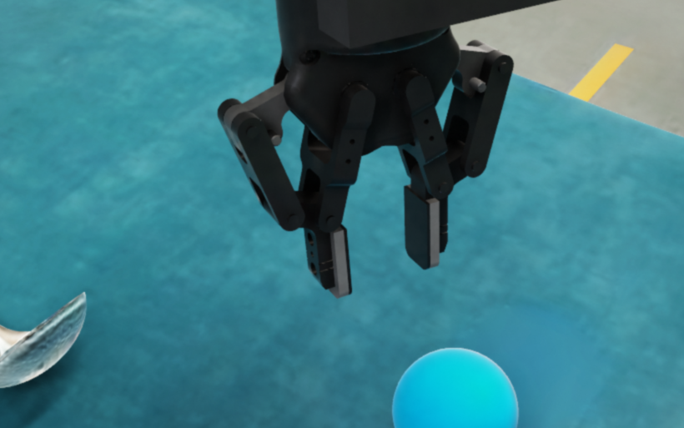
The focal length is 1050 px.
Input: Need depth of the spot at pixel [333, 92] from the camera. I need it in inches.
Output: 17.4 in
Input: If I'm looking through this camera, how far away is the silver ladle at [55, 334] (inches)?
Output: 21.5 in
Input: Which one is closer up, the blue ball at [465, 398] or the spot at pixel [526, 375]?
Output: the blue ball at [465, 398]
